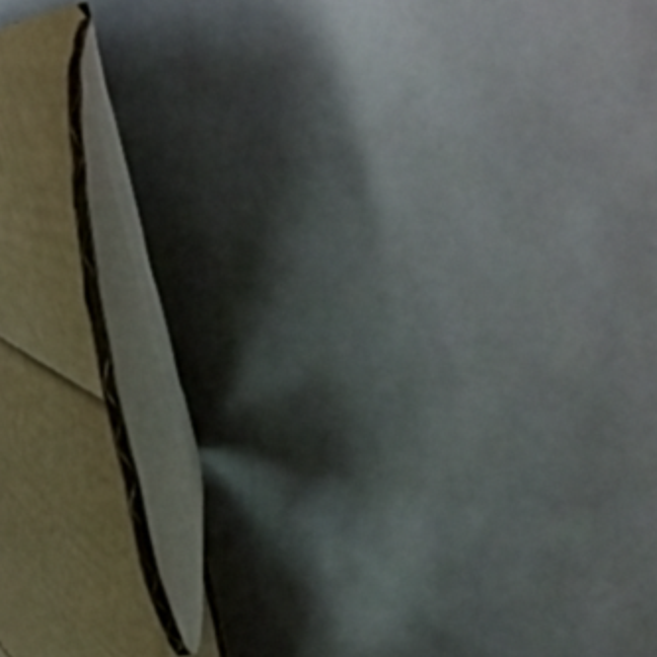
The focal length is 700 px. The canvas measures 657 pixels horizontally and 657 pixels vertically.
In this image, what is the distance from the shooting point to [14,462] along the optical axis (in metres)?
0.137

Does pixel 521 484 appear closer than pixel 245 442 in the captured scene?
Yes

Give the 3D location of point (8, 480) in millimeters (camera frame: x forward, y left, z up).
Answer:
(141, 71, -33)

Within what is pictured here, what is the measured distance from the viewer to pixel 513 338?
2.36 inches

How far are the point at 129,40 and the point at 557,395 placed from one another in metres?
0.070

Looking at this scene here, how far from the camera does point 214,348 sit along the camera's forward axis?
0.088m

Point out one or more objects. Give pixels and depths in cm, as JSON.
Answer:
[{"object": "brown unfolded cardboard box", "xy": [89, 513], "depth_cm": 11.6}]

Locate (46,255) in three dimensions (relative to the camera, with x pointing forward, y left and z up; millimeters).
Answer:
(96, 41, 11)

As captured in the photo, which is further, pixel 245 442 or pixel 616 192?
pixel 245 442

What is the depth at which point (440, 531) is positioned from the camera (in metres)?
0.068

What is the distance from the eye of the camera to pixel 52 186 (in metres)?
0.085

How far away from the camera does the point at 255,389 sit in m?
0.084

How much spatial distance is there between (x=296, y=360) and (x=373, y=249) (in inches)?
0.67

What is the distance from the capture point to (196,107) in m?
0.082

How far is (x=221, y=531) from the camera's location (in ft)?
0.308

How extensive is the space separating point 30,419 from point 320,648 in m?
0.077

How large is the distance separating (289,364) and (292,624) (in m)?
0.036
